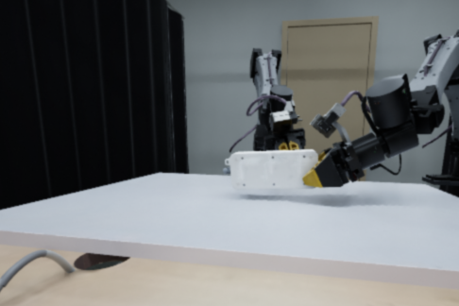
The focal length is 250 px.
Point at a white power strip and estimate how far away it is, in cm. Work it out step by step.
Pixel: (246, 176)
Edge pixels: (223, 170), (311, 169)
Apparent span = sqrt((311 - 223)**2 + (170 - 169)**2) = 88 px
Actual span ~ 17.0 cm
Distance = focal length * actual span / apparent span = 250 * 17.0 / 88 = 48.3 cm
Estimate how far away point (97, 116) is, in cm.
150.3
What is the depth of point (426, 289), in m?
0.236
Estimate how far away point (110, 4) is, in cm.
159.5
